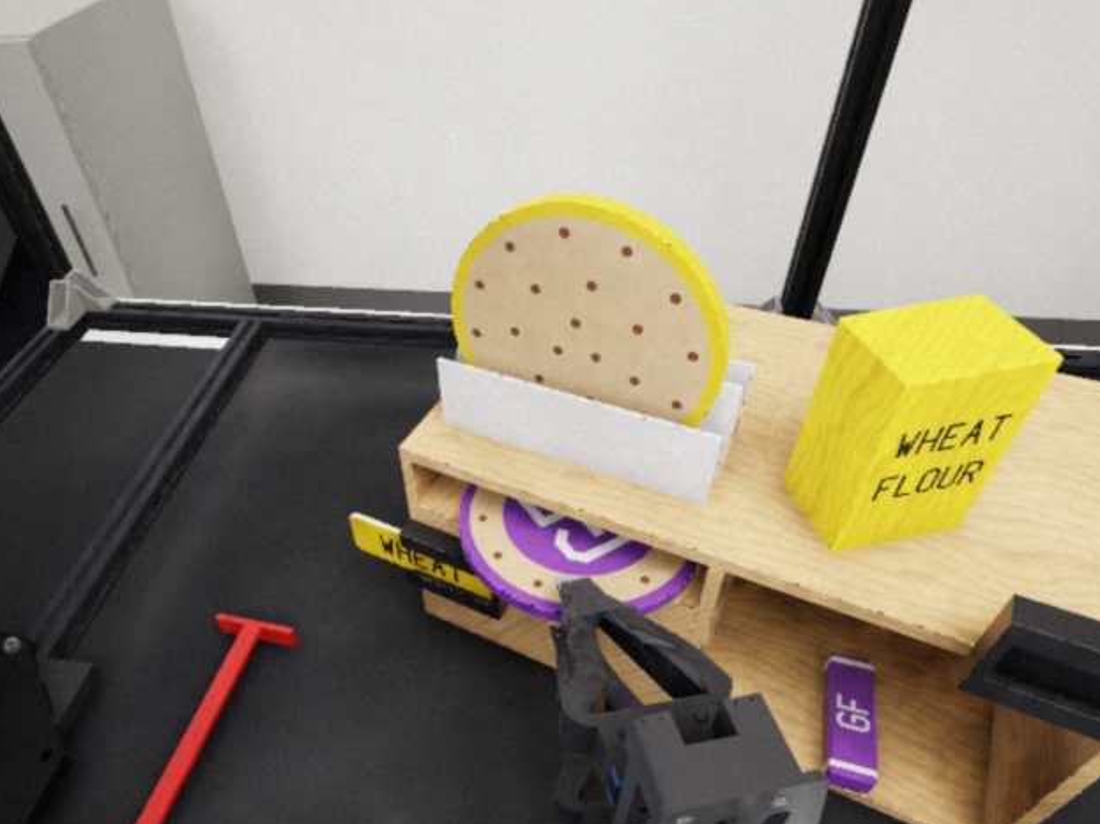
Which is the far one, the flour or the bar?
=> The bar
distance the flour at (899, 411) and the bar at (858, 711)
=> 18.1 cm
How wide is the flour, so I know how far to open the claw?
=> 6.7 cm
